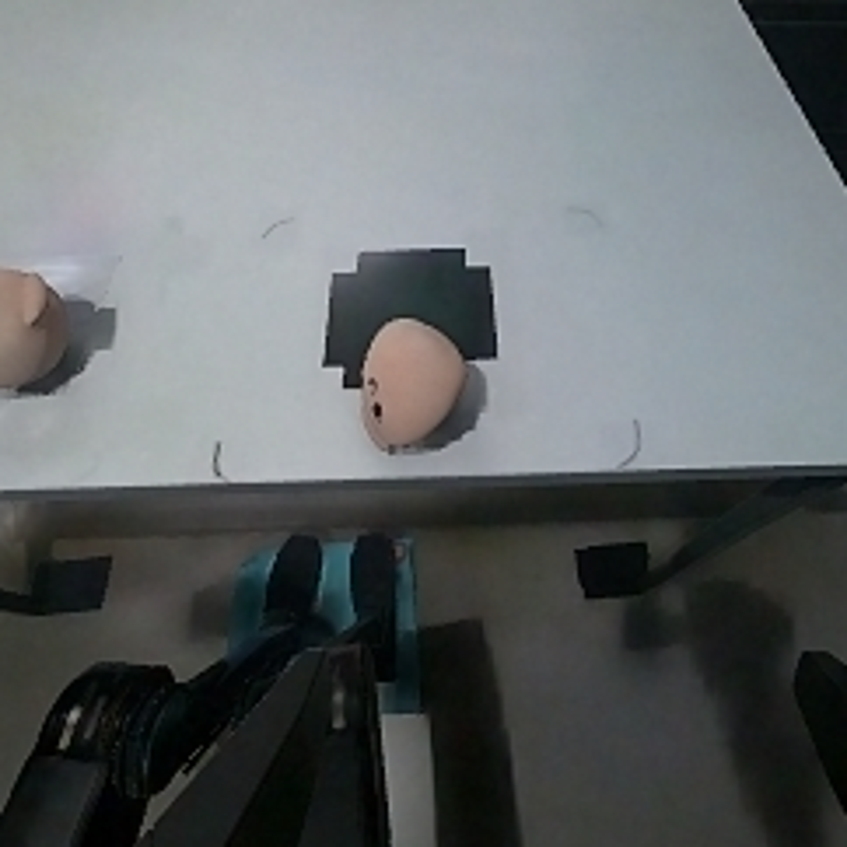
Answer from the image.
Q: What's the minimum gripper opening that fits around the rounded peach-colored toy at pixel (425, 369)?
A: about 8.7 centimeters
Q: The rounded peach-colored toy at pixel (425, 369) — depth?
A: about 37.3 centimeters
